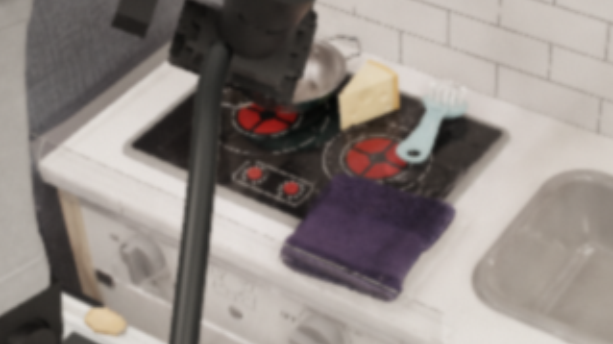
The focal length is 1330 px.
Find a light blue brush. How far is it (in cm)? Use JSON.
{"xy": [452, 104], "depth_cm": 113.0}
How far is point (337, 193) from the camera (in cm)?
105.3
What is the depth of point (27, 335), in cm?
78.9
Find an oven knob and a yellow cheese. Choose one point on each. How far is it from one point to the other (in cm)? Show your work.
Oven knob: pixel (145, 264), depth ≈ 111.8 cm
Yellow cheese: pixel (371, 77), depth ≈ 113.1 cm
Offset in the image plane ≈ 24.8 cm
Depth offset = 113.1 - 111.8 = 1.3 cm
Straight-line distance = √(offset in the image plane² + depth offset²) = √(24.8² + 1.3²) = 24.8 cm
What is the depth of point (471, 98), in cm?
117.3
